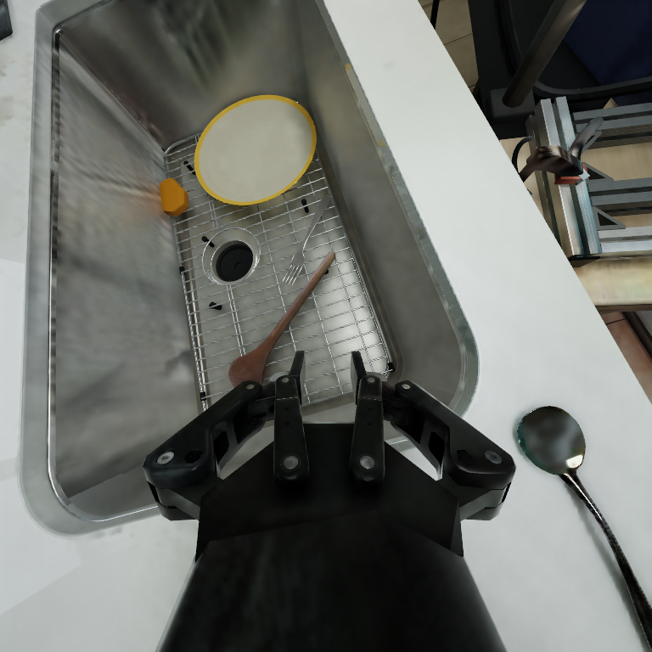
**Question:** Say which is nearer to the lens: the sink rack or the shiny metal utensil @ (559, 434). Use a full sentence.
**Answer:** Between the sink rack and the shiny metal utensil @ (559, 434), the lens is nearest to the shiny metal utensil.

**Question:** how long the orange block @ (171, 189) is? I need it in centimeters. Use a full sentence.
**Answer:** From one end to the other, the orange block @ (171, 189) is roughly 8.3 centimeters.

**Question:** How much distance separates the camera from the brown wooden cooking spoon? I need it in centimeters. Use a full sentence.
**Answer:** The camera is separated from the brown wooden cooking spoon by 41.5 centimeters.

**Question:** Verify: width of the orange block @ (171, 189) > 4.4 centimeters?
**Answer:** Yes.

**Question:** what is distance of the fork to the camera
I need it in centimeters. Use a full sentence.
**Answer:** Relative to the camera, the fork sits at a depth of 45.0 centimeters.

